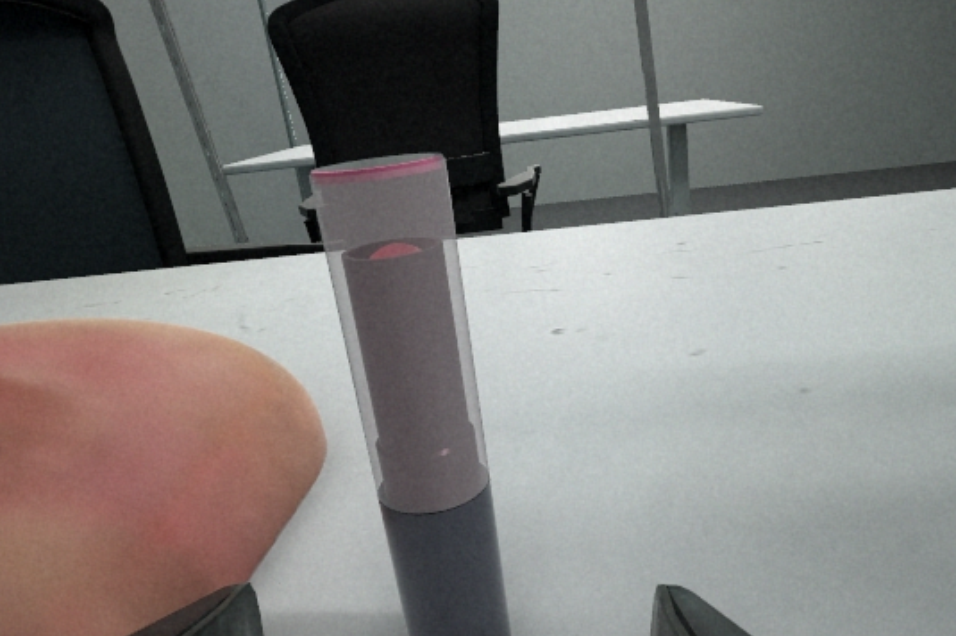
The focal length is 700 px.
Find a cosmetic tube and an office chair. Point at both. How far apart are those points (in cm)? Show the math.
Cosmetic tube: pixel (411, 277), depth ≈ 9.6 cm
Office chair: pixel (335, 58), depth ≈ 143.3 cm
Difference across the image ≈ 74.1 cm
Depth difference = 143.3 − 9.6 = 133.7 cm
Total distance = √(difference across the image² + depth difference²) = √(74.1² + 133.7²) = 152.9 cm
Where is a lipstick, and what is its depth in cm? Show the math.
Location: (442, 543)
Opposite edges: (398, 594), (503, 575)
Span in pixels = √((503 − 398)² + (594 − 575)²) = 107 px
Actual span ≈ 1.8 cm
Depth = focal length × actual span ÷ span in pixels = 700 × 1.8 ÷ 107 = 11.8 cm
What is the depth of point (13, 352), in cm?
15.4
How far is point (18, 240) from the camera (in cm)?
99.2
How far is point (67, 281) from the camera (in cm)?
52.1
